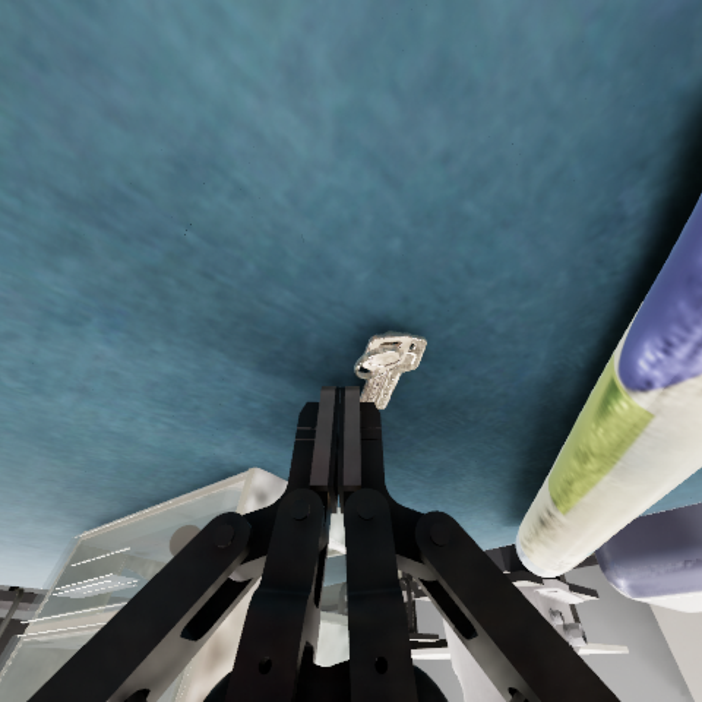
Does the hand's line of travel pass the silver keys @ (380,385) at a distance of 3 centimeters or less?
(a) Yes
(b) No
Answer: (a) Yes
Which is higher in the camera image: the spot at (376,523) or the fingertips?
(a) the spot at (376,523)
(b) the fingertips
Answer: (b) the fingertips
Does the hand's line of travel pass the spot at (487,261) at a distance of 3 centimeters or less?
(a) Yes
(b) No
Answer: (b) No
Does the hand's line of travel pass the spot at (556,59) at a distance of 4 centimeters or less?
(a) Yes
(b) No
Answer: (b) No
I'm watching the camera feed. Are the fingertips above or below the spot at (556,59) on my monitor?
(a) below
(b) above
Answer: (a) below
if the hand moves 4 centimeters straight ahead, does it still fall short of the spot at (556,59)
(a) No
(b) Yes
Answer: (a) No
